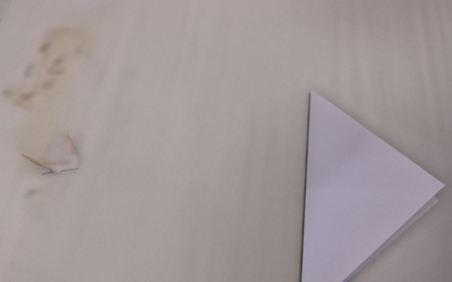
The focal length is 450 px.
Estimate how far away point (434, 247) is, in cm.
23.1
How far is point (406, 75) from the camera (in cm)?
28.9
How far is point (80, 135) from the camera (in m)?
0.29
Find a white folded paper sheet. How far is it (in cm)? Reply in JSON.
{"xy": [340, 185], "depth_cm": 24.5}
